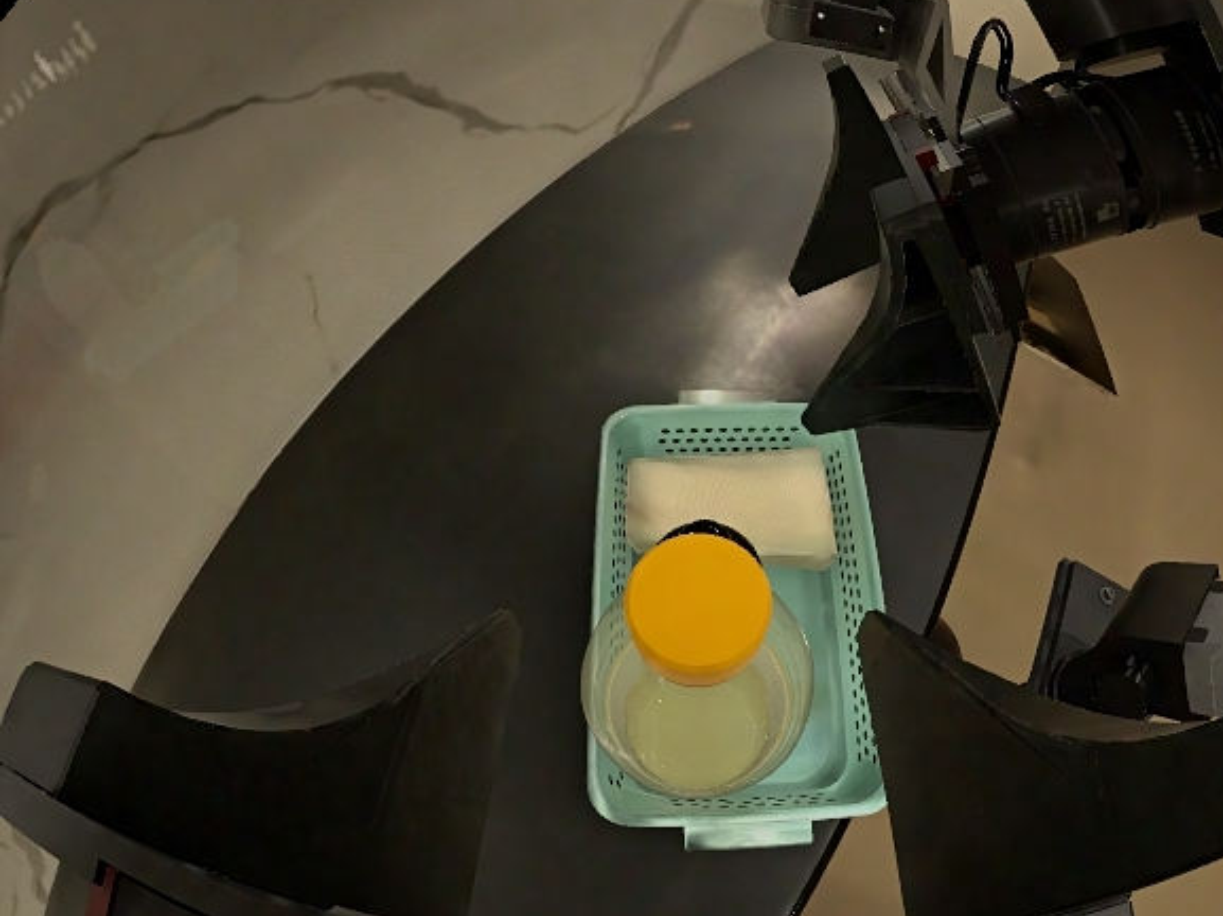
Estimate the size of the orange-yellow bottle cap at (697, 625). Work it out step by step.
Physical size ≈ 3.4 cm
Endpoints: (697, 534), (697, 684)
Size in pixels = 684 − 534 = 150 px
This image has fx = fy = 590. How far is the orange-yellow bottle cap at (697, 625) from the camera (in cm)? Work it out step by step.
Distance = focal length × physical size ÷ size in pixels = 590 × 3.4 ÷ 150 = 13.4 cm
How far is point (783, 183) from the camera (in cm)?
62.5
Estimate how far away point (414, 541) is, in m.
0.437
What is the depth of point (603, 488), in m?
0.380
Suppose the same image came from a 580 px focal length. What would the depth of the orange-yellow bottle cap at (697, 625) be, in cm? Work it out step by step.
Distance = focal length × physical size ÷ size in pixels = 580 × 3.4 ÷ 150 = 13.1 cm
